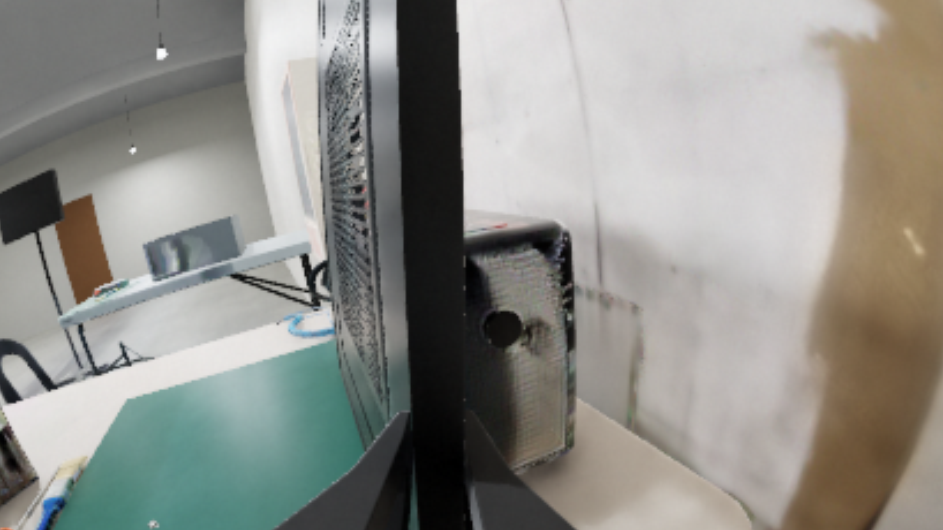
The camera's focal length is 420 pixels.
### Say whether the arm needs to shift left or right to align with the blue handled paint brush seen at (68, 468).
Left

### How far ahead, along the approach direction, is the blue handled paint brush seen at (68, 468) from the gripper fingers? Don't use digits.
Seventy millimetres

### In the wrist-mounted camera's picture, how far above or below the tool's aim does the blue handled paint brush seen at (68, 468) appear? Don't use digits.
One hundred seventy-seven millimetres down

